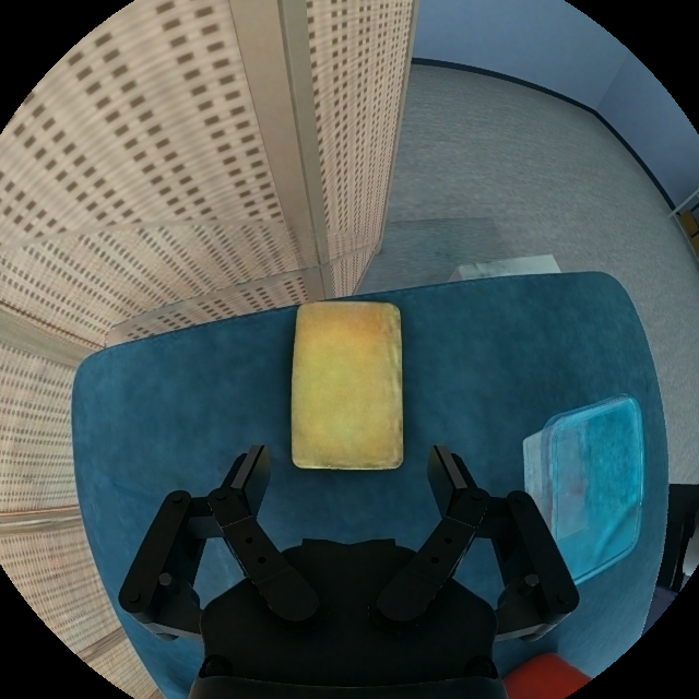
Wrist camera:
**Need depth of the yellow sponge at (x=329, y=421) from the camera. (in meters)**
0.167

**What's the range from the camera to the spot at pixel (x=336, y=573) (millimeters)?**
65

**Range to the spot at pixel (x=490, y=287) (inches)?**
9.0

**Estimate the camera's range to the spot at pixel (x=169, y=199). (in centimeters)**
22.0

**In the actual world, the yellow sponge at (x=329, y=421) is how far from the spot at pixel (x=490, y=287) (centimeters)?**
18.2

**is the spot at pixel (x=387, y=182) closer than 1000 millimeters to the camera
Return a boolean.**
true

